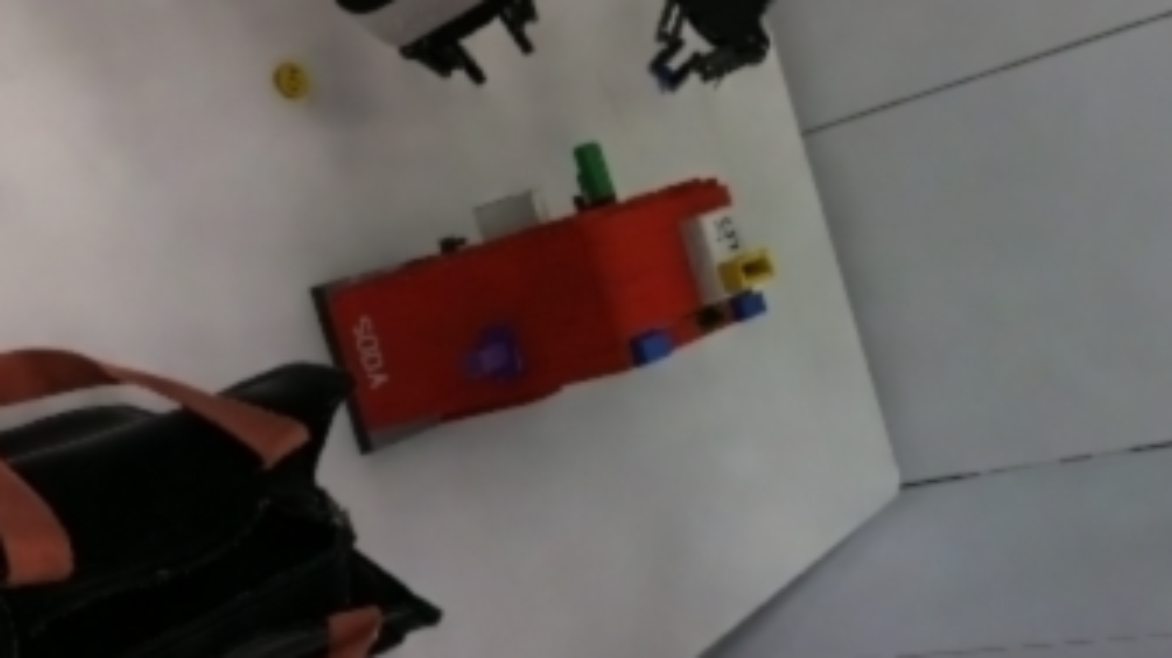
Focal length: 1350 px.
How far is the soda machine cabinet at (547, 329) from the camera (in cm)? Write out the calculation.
Physical span: about 8.6 cm
Edges: (520, 242), (564, 384)
Apparent span = sqrt((564 - 520)^2 + (384 - 242)^2) = 149 px
Distance = focal length * physical span / apparent span = 1350 * 8.6 / 149 = 77.9 cm
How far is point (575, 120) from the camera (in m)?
1.128
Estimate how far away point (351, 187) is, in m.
0.908
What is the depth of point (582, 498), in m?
1.029
